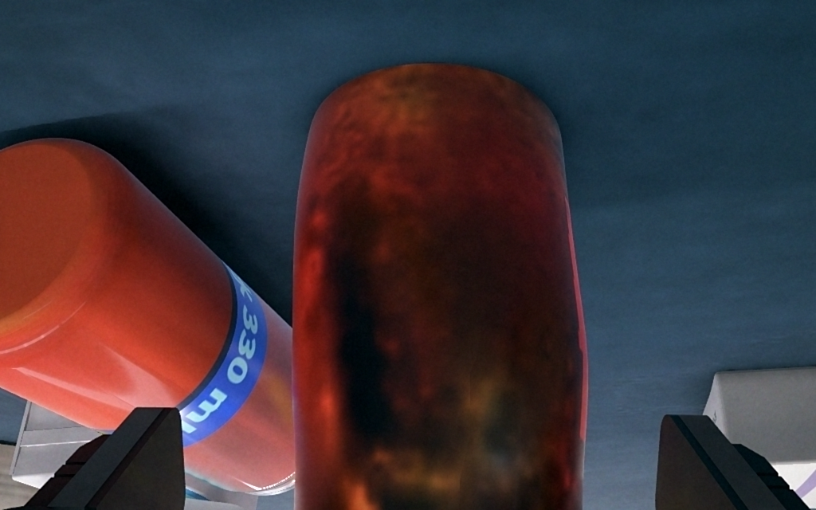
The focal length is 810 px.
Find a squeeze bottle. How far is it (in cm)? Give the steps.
Location: (480, 256)
Endpoints: (293, 286), (579, 286)
Size in the image = 579 - 293 = 286 px
Actual size ~ 5.7 cm
Distance = focal length * actual size / size in the image = 810 * 5.7 / 286 = 16.1 cm
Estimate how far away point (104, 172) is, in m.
0.178
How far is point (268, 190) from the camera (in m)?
0.212
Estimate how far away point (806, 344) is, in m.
0.295
